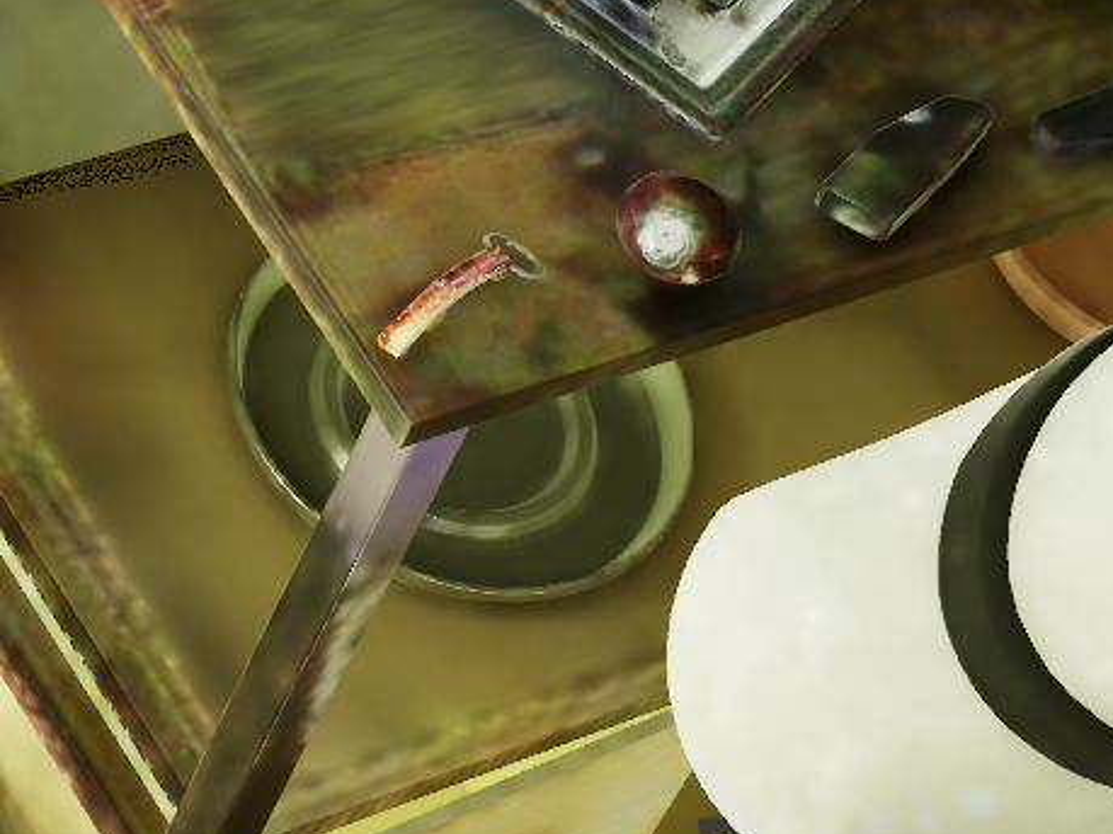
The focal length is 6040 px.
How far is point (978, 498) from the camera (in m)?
1.42
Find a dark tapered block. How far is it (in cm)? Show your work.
Position in the image: (886, 183)
Edge pixels: (877, 130), (935, 188)
Size in the image = sqrt((935 - 877)^2 + (188 - 130)^2) = 82 px
Physical size ≈ 3.1 cm
Depth = focal length * physical size / size in the image = 6040 * 3.1 / 82 = 228.3 cm
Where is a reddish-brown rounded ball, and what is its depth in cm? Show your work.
Position in the image: (655, 224)
Edge pixels: (618, 207), (739, 247)
Size in the image = sqrt((739 - 618)^2 + (247 - 207)^2) = 127 px
Physical size ≈ 4.6 cm
Depth = focal length * physical size / size in the image = 6040 * 4.6 / 127 = 218.8 cm
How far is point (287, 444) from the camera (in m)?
2.51
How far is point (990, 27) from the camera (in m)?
2.32
